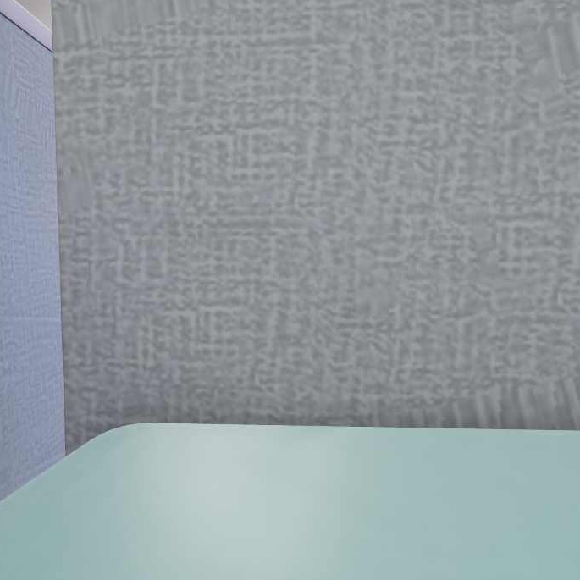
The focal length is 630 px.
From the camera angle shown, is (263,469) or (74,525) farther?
(263,469)

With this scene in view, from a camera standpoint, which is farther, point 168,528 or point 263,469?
point 263,469

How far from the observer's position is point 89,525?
11.6 centimetres

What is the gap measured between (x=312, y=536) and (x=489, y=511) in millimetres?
35

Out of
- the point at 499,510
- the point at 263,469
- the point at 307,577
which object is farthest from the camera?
the point at 263,469

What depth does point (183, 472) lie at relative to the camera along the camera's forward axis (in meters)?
0.14

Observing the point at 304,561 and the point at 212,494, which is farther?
the point at 212,494

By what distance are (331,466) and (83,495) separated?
54mm

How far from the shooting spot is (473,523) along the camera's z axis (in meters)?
0.11

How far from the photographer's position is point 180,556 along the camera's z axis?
4.11 inches

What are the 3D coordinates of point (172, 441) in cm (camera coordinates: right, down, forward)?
(-3.0, 3.9, 16.4)

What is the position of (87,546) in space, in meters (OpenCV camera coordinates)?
(-0.034, 0.044, 0.108)

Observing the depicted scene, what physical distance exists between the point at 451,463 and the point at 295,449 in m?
0.04

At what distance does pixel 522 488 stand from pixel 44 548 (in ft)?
0.30

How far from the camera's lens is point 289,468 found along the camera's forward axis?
14.3cm

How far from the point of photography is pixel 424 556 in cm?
10.3

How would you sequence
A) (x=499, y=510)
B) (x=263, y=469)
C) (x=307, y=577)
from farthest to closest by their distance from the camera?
1. (x=263, y=469)
2. (x=499, y=510)
3. (x=307, y=577)

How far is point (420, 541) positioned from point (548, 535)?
2.3 centimetres

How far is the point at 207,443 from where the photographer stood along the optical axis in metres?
0.16

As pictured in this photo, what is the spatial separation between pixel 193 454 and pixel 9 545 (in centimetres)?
5.1

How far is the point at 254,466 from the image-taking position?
0.474 feet

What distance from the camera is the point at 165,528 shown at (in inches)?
4.51

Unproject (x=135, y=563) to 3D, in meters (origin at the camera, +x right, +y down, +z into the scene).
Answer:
(-0.025, 0.044, 0.102)
